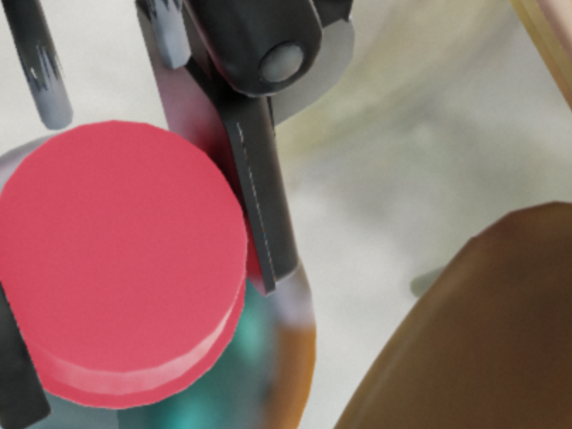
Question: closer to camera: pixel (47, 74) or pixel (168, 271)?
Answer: Pixel (47, 74)

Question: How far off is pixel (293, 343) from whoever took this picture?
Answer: 0.264 meters

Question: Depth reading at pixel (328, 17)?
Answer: 0.214 meters

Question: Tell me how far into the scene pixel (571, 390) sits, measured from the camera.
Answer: 1.180 meters

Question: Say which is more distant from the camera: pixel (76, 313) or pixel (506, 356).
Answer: Pixel (506, 356)

